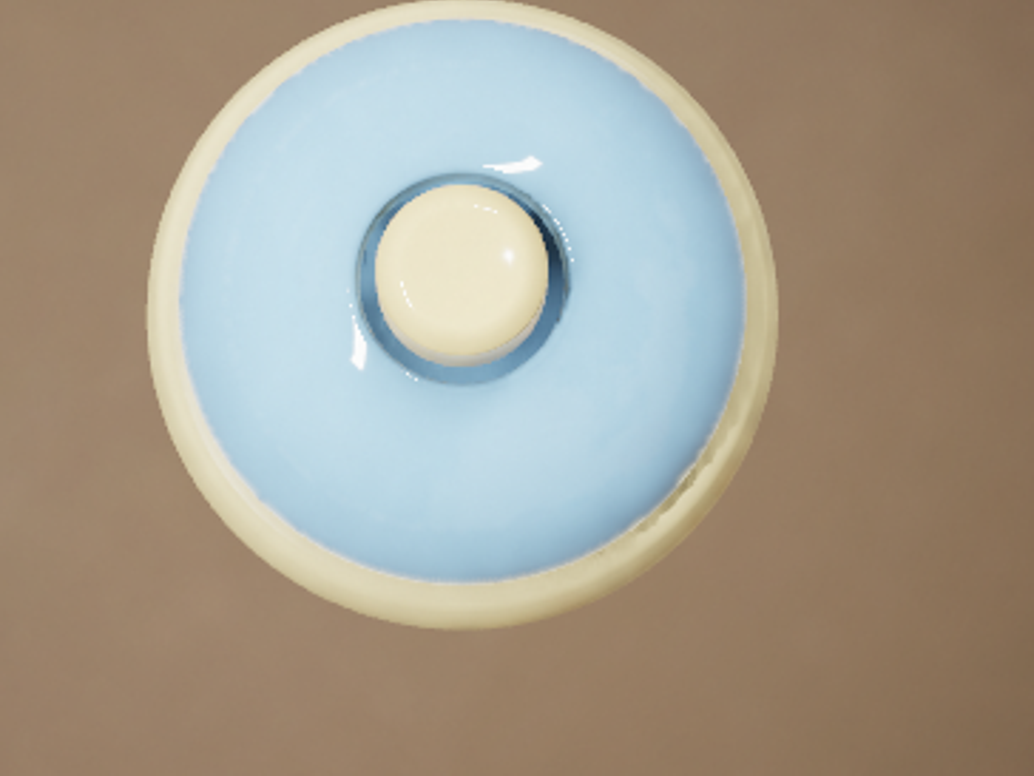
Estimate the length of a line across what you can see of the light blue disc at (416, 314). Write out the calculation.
Physical size ≈ 6.7 cm
Edge pixels: (147, 314), (777, 314)
Size in the image = 777 - 147 = 630 px
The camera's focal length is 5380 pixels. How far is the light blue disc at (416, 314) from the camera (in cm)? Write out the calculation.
Distance from the camera = focal length × physical size / size in the image = 5380 × 6.7 / 630 = 57.2 cm
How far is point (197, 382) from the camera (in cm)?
56.3
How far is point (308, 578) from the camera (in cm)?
57.1
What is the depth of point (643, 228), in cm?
55.1
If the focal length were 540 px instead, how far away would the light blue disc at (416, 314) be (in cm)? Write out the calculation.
Distance from the camera = focal length × physical size / size in the image = 540 × 6.7 / 630 = 5.7 cm
